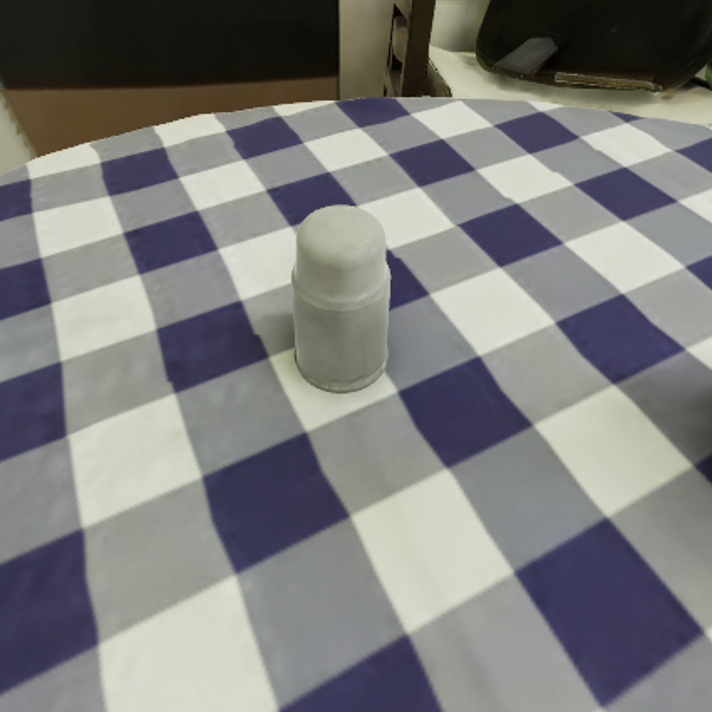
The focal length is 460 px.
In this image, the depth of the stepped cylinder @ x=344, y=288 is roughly 153 millimeters.
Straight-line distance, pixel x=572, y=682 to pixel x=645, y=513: 65 millimeters.
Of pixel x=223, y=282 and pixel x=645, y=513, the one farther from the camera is pixel x=223, y=282.
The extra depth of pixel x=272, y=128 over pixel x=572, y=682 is 192 millimeters.
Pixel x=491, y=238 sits 259 millimeters from the camera.
